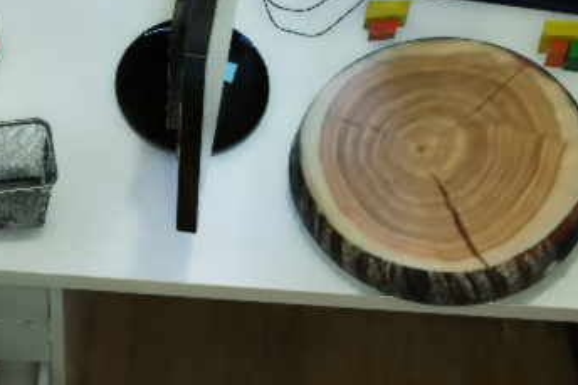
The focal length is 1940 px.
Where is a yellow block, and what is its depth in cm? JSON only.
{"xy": [387, 5], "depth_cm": 248.9}
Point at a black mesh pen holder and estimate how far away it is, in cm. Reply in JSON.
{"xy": [5, 212], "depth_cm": 230.6}
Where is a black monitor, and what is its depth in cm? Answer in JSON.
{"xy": [210, 66], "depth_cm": 200.1}
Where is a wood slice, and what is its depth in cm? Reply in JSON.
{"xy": [385, 147], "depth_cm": 231.2}
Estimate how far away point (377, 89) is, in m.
2.359
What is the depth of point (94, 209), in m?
2.319
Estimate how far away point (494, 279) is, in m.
2.218
